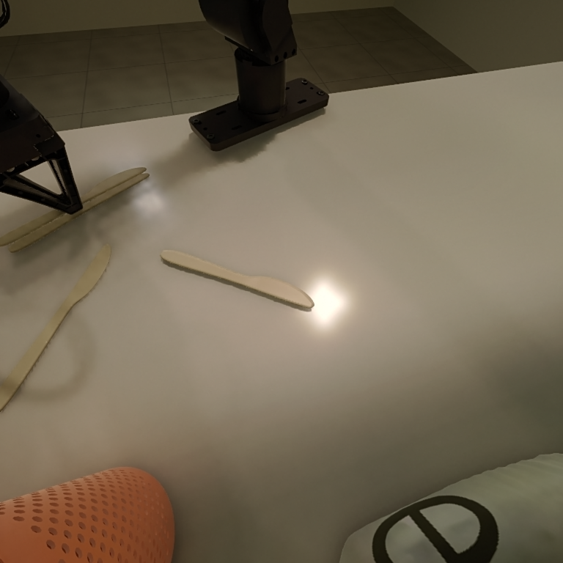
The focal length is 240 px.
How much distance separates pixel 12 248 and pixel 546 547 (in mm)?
433

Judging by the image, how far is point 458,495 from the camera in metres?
0.146

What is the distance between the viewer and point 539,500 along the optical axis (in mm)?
124

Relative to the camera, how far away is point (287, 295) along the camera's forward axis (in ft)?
0.738

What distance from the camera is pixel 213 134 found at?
30.9cm

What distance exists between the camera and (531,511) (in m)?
0.118

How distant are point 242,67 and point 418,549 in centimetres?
42.6

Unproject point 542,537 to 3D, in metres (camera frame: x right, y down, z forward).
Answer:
(0.116, 0.113, 0.107)

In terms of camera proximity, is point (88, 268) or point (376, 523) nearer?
point (376, 523)

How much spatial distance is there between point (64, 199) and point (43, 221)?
30 mm

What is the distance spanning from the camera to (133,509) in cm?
12.5

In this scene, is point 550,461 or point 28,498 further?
point 550,461

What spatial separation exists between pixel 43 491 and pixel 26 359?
0.134 meters

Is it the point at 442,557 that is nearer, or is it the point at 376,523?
the point at 442,557

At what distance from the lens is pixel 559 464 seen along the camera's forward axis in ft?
0.491

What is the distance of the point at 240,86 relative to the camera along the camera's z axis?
30.3 centimetres

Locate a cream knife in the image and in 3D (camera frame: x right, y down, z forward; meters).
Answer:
(37,225), at (-0.244, -0.056, 0.242)

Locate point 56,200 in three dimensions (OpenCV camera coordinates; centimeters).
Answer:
(-21.9, -7.9, 23.5)
